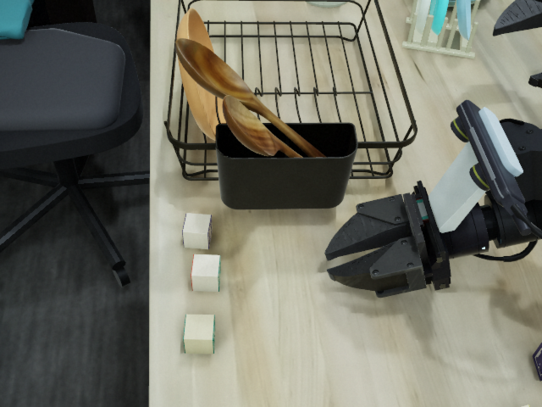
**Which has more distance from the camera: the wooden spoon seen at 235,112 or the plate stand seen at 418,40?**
It would be the plate stand.

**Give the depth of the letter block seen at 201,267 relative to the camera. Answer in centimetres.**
Approximately 68.7 cm.

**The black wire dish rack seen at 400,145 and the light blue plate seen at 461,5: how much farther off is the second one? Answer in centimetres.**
22.5 cm.

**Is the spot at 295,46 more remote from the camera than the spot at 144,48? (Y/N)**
N

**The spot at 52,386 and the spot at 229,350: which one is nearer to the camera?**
That would be the spot at 229,350.

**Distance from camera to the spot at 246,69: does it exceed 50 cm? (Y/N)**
Y

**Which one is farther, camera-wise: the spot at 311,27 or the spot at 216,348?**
The farther one is the spot at 311,27.

